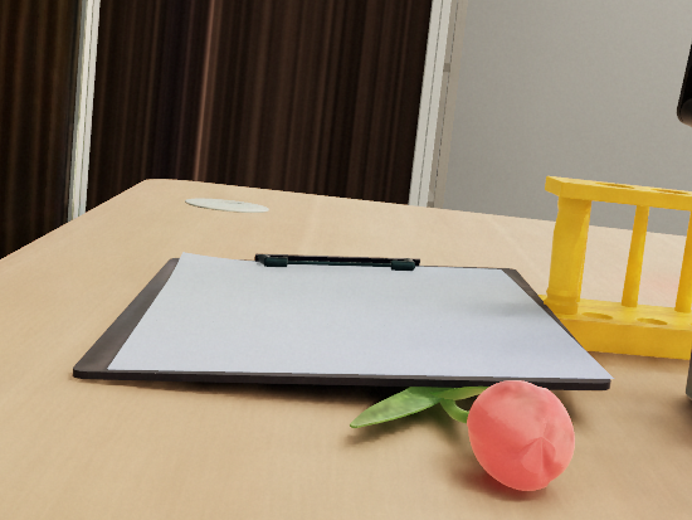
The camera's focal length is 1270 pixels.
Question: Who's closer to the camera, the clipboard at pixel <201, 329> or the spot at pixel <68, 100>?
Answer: The clipboard at pixel <201, 329>, I think.

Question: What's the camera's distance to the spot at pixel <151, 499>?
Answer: 39.0 centimeters or so.

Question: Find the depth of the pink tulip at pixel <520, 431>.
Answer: About 41.6 centimeters.

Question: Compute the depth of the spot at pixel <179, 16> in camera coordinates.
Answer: That's 203.1 centimeters.

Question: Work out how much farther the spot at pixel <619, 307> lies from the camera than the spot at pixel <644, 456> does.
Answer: The gap is 24.3 centimeters.

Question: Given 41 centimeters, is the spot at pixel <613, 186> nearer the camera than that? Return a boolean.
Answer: false

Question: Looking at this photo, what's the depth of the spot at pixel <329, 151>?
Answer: 210.9 centimeters or so.

